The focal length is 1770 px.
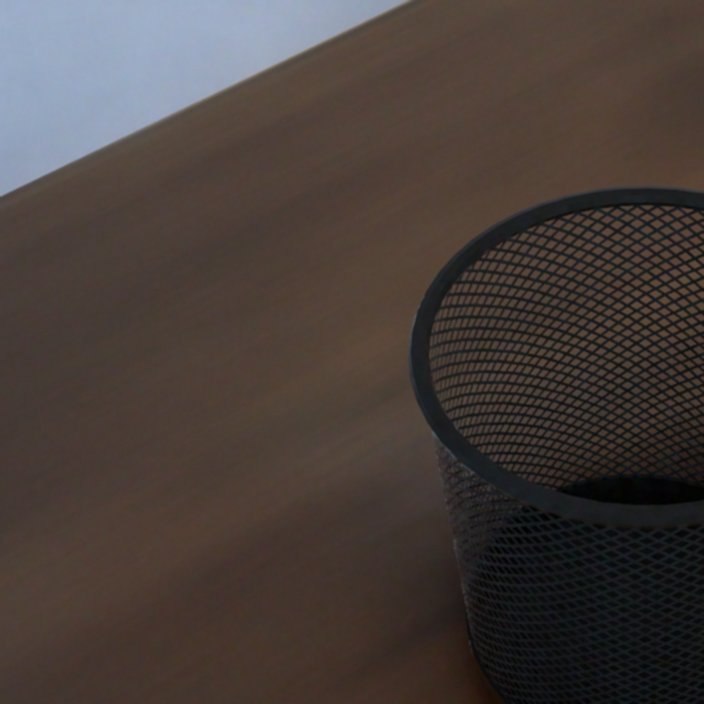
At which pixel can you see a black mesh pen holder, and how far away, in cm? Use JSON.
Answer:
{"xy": [537, 622], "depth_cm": 35.7}

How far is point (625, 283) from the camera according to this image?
39.4cm

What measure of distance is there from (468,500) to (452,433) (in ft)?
0.06

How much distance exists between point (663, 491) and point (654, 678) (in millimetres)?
53

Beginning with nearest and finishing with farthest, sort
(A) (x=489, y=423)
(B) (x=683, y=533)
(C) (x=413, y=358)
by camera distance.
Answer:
(C) (x=413, y=358) < (A) (x=489, y=423) < (B) (x=683, y=533)

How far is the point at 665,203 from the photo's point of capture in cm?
37.5

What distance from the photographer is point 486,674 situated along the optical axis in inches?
15.76

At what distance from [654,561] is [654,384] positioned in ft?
0.31

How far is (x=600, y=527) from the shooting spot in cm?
43.5

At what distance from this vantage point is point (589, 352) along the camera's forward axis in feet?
1.34

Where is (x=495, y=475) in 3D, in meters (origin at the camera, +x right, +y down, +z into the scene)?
(0.026, 0.023, 0.325)

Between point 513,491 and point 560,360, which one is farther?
point 560,360

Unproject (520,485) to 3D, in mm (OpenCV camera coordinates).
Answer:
(31, 24, 323)

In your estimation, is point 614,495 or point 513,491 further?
point 614,495

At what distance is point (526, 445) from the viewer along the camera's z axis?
41.9cm

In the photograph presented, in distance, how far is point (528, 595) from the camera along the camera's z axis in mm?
351

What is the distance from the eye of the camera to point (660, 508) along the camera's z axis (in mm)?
315

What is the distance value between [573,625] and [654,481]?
0.04 m
